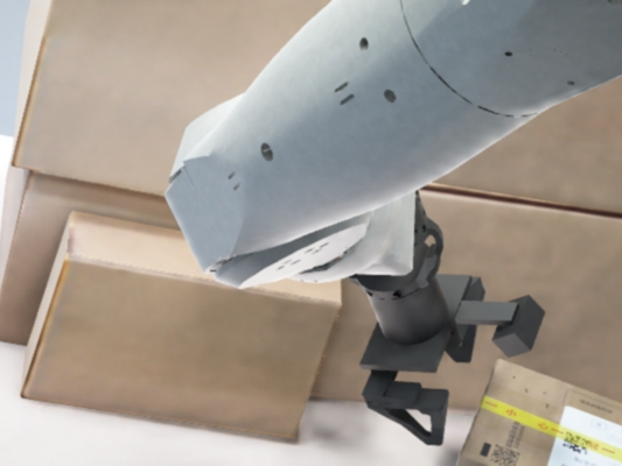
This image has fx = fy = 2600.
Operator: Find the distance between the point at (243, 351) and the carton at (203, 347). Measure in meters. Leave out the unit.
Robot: 0.03
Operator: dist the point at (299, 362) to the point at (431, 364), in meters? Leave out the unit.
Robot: 0.16
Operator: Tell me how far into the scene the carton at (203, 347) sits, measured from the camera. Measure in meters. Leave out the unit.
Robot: 2.16
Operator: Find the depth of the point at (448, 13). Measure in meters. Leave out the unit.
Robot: 1.29
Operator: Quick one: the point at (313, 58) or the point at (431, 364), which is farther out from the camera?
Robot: point at (431, 364)
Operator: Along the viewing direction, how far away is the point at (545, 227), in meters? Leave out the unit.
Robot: 2.20
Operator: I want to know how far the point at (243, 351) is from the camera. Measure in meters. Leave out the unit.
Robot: 2.17
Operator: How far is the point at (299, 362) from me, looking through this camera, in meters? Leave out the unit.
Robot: 2.18
